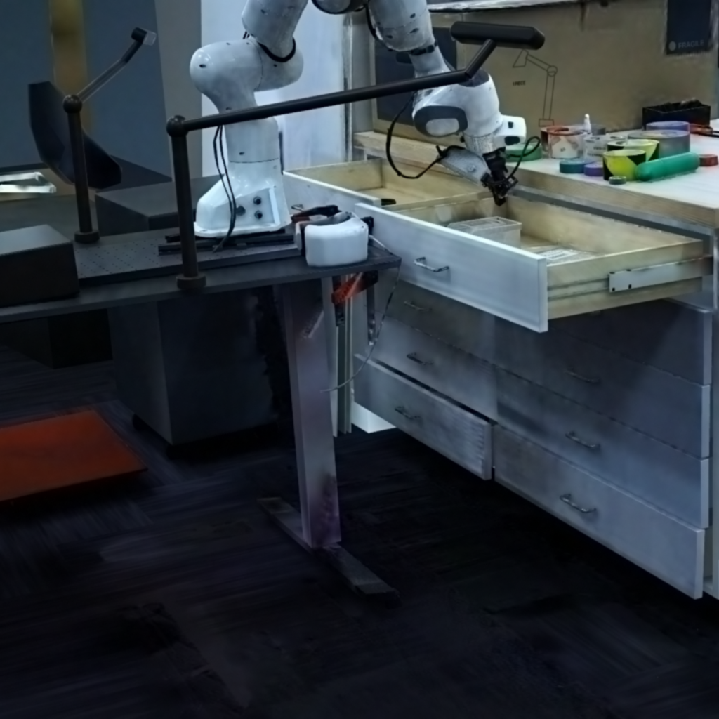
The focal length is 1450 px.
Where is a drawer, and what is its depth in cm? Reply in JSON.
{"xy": [659, 540], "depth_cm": 287.4}
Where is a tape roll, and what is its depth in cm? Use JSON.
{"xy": [559, 140], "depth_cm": 325.2}
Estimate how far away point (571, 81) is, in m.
3.565
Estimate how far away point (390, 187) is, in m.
3.941
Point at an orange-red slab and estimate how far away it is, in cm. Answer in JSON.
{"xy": [57, 464], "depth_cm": 387.2}
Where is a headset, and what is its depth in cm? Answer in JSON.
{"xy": [334, 245], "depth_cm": 285.6}
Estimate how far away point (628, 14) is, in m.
3.591
